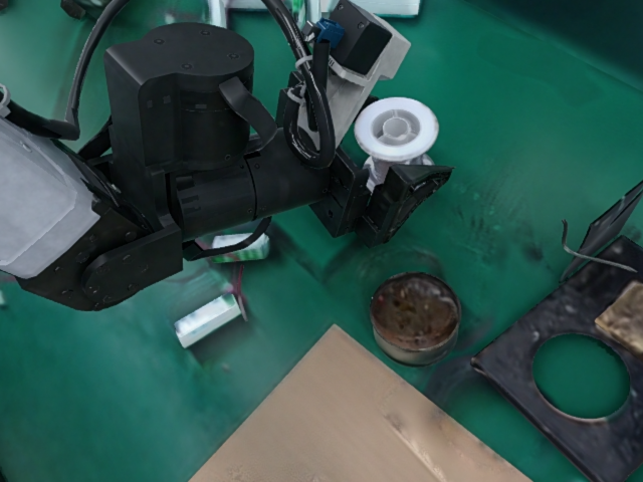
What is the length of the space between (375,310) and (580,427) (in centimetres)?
15.3

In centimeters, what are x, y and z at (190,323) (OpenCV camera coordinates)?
(-9.9, 6.3, 39.0)

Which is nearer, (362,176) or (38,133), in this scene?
(38,133)

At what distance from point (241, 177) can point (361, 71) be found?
0.319ft

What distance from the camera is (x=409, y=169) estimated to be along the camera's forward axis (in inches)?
13.65

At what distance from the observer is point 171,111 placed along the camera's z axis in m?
0.258

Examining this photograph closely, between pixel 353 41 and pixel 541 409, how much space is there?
0.260 meters

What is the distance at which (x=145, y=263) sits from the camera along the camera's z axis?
11.18 inches

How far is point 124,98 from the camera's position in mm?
254

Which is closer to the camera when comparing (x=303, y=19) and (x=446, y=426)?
(x=446, y=426)

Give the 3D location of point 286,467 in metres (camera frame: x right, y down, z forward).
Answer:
(-0.023, 0.153, 0.347)

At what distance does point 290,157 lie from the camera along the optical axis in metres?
0.336

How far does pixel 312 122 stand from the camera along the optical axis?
312 millimetres

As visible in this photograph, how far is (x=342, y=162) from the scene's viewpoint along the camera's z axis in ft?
1.093

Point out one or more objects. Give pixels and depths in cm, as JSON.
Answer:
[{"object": "white green battery", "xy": [229, 306], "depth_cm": 39.4}, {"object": "black stand", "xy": [509, 360], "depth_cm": 35.1}, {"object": "brown sponge", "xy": [631, 322], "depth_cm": 35.3}]

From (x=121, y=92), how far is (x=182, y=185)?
0.065m

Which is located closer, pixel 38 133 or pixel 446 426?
pixel 38 133

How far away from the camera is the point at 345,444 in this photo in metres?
0.349
